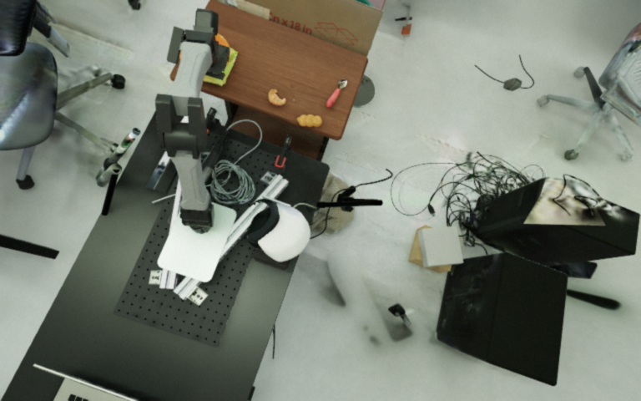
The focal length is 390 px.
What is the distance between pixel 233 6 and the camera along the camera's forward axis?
1.384 metres

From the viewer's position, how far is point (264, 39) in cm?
135.3

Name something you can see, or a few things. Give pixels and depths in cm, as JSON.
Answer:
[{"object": "headset", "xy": [287, 222], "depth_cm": 108.1}, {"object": "black box", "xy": [507, 307], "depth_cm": 142.2}, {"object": "black computer", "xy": [568, 212], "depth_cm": 154.1}, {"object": "swivel chair", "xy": [625, 59], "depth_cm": 182.0}, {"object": "stacked boxes", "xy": [441, 242], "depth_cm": 185.4}, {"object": "grey chair", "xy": [32, 104], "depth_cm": 143.3}]

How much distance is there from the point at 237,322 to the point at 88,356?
1.316 feet

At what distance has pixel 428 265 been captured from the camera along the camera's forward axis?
71.52 inches

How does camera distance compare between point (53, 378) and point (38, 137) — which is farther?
point (38, 137)

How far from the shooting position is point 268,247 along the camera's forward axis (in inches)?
41.25

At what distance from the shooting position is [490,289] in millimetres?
1506

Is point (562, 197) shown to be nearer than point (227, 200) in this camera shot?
No

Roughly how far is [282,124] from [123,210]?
105.2 cm

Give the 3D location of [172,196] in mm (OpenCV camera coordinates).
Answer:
(-454, -12, 1185)

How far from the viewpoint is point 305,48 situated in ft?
4.477

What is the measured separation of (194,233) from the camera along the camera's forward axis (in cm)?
112.2

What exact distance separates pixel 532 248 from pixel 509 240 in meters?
0.117

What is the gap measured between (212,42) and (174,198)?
19.24 inches

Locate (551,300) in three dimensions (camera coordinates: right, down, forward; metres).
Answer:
(0.867, 0.375, 1.454)

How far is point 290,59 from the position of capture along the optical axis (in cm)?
134.4

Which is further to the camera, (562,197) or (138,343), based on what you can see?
(562,197)
